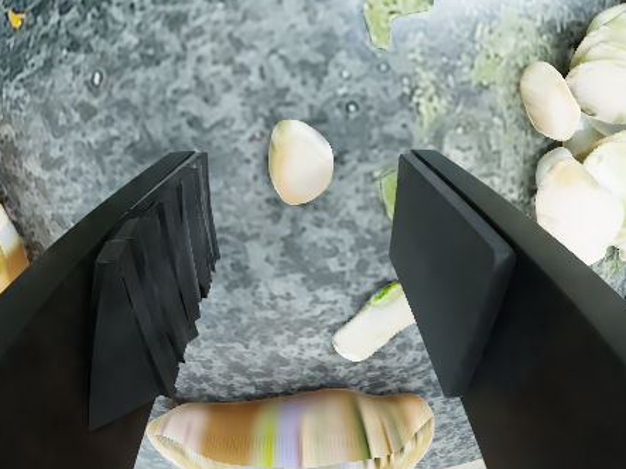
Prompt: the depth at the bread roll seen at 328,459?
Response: 12.7 centimetres

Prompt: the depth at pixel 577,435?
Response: 2.2 centimetres

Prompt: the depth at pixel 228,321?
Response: 15.1 centimetres

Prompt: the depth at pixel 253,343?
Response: 15.7 centimetres

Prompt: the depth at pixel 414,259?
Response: 6.7 centimetres

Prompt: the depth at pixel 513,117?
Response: 11.3 centimetres

